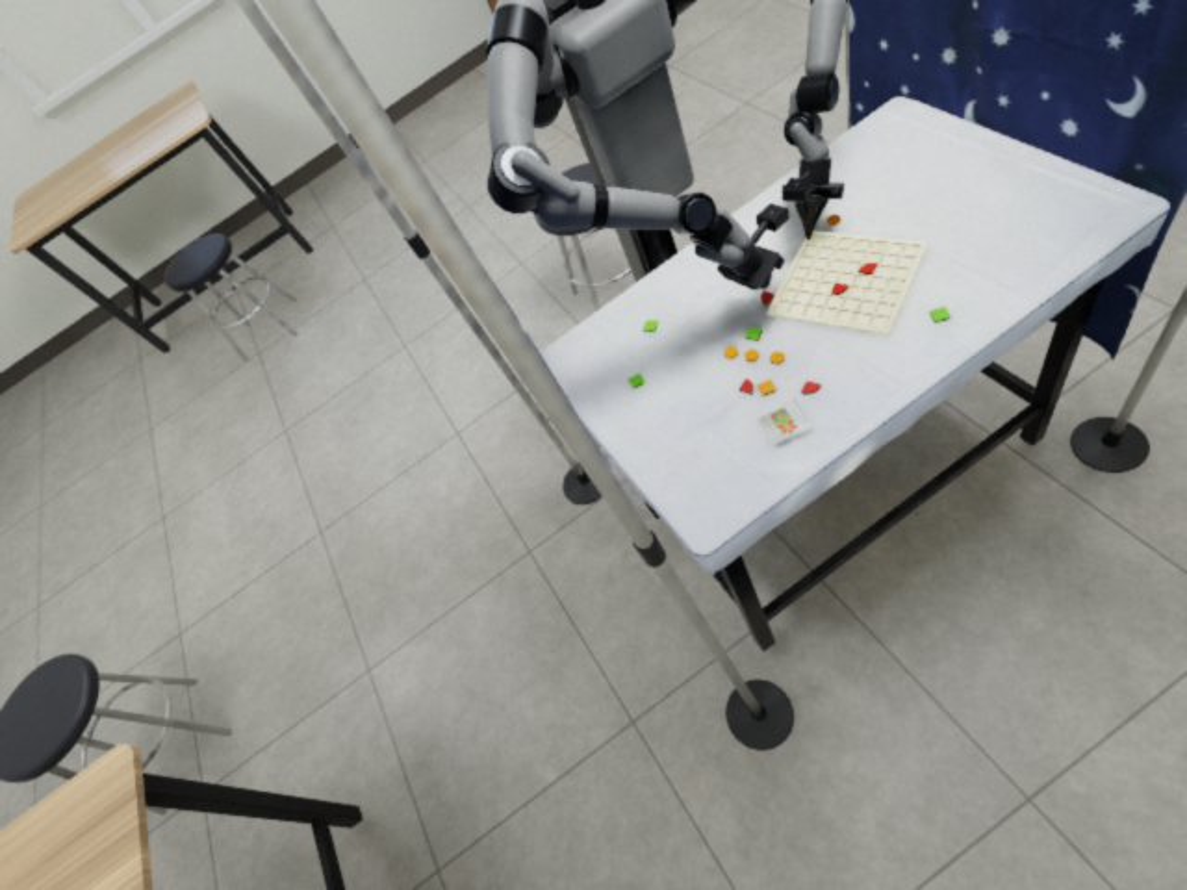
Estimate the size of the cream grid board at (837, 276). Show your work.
True size ≈ 22.0 cm
Endpoints: (789, 268), (908, 288)
Apparent size = √((908 − 789)² + (288 − 268)²) = 121 px
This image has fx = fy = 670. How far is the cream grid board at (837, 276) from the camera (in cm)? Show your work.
Depth = focal length × true size / apparent size = 670 × 22.0 / 121 = 121.8 cm
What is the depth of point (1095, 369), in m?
1.762
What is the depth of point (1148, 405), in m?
1.669
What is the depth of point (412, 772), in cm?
180.5
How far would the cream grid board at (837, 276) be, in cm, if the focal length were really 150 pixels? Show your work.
Depth = focal length × true size / apparent size = 150 × 22.0 / 121 = 27.3 cm
